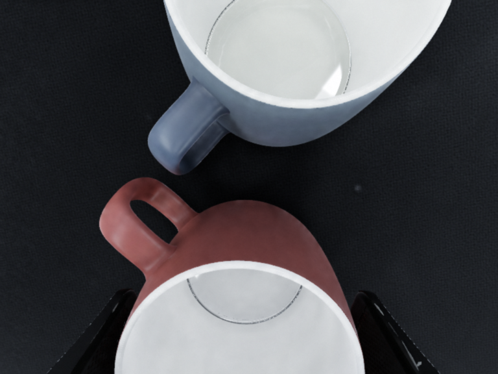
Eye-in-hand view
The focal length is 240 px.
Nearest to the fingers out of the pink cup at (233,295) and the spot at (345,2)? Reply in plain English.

Between the pink cup at (233,295) and the spot at (345,2), the end effector is closest to the pink cup at (233,295).

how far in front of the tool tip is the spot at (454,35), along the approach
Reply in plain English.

Looking down the gripper's axis, the fingertips are behind the spot at (454,35) by 0.109 meters.

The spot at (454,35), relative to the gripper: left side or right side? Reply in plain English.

The side of the gripper that the spot at (454,35) is on is the right.

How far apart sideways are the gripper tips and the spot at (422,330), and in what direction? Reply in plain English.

The left-right offset of the spot at (422,330) with respect to the end effector is 0.122 meters right.

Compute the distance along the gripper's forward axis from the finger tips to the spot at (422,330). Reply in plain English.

For the fingertips to be even with the spot at (422,330), the arm must advance 0.024 meters.

